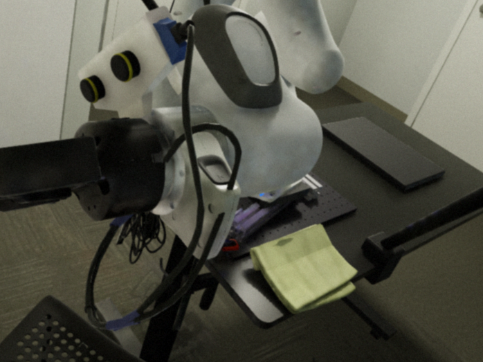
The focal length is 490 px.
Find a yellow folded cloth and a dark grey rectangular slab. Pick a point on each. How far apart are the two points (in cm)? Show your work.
Yellow folded cloth: at (320, 277), depth: about 102.0 cm
Dark grey rectangular slab: at (378, 142), depth: about 163.7 cm
Gap in the image plane: about 45.3 cm
Depth gap = 163.7 - 102.0 = 61.7 cm
Total distance = sqrt(gap in the image plane^2 + depth gap^2) = sqrt(45.3^2 + 61.7^2) = 76.5 cm
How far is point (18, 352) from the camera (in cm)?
105.6
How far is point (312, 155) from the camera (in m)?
0.455
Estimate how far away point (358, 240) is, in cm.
119.6
